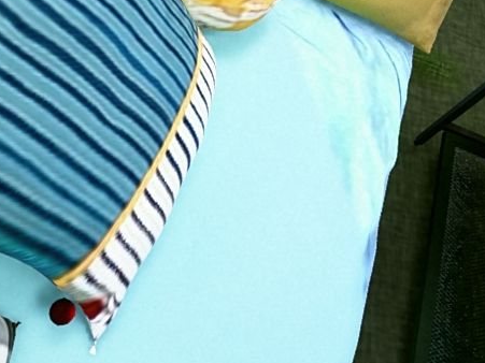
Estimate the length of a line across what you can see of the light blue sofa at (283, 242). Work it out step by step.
Physical span: about 28.3 cm
Edges: (205, 212), (369, 275)
Apparent span = sqrt((369 - 205)^2 + (275 - 212)^2) = 176 px
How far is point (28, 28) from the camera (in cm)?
53.6
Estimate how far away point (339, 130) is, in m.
0.939
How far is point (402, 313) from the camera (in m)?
1.269
